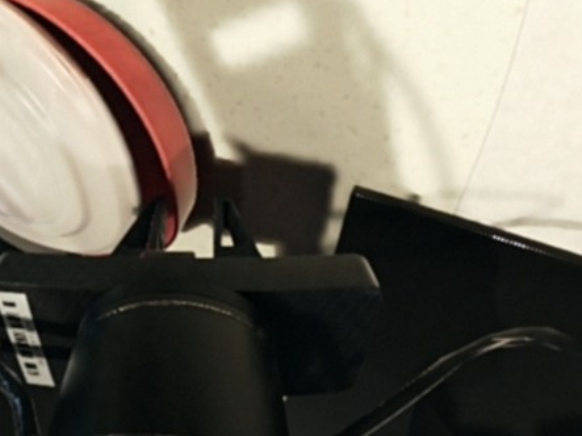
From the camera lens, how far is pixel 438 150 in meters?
0.178

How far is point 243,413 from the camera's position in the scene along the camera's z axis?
0.082 m

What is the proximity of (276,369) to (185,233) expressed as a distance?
169mm

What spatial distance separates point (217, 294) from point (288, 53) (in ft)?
0.350

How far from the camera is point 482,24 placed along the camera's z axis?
5.50 inches

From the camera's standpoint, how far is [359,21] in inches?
6.06

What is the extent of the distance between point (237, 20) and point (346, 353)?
0.132m

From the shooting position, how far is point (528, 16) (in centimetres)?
13.2

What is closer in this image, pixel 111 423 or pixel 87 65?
pixel 111 423

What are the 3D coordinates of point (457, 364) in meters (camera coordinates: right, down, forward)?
(0.048, 0.042, 0.118)

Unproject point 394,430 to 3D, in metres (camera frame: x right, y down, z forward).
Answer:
(0.087, 0.168, 0.325)

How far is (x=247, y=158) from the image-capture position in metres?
0.212

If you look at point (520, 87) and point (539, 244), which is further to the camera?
point (539, 244)

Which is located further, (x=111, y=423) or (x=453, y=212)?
(x=453, y=212)

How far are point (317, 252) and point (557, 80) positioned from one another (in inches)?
5.69

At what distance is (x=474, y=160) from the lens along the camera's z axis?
17.5 centimetres

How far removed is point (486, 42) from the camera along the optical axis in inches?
5.65
